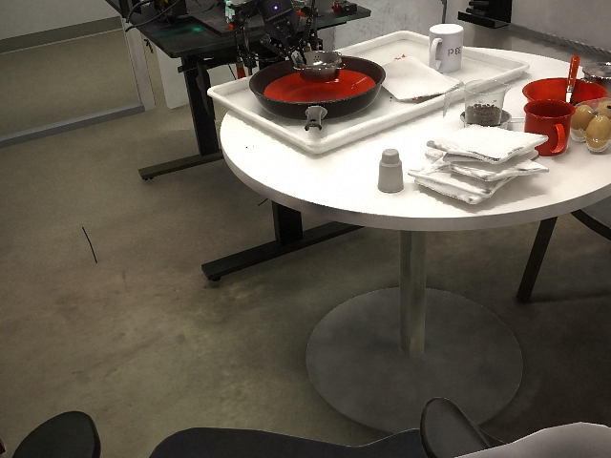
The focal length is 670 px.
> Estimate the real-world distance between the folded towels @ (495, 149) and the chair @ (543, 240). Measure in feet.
approx 2.9 ft
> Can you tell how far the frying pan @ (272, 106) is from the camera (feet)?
4.8 ft or so.
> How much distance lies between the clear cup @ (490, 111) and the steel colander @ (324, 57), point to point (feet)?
My estimate is 1.4 ft.
